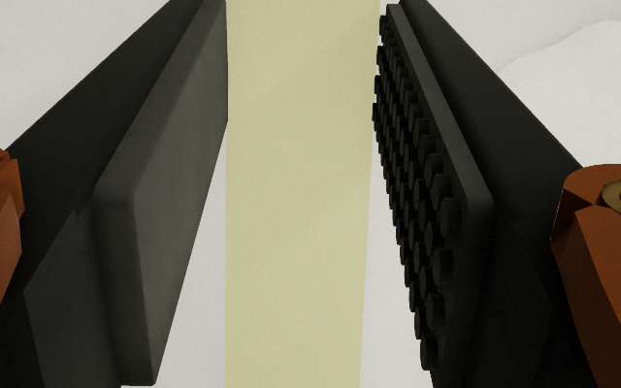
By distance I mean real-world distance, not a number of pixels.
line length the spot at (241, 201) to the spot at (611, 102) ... 89 millimetres.
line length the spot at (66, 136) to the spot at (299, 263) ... 66 millimetres.
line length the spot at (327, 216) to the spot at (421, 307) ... 52 millimetres.
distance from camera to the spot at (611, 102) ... 148 millimetres.
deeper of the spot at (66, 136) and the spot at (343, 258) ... The spot at (343, 258).
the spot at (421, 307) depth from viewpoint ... 64 millimetres.
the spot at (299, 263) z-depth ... 117 millimetres.
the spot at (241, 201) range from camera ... 114 millimetres.
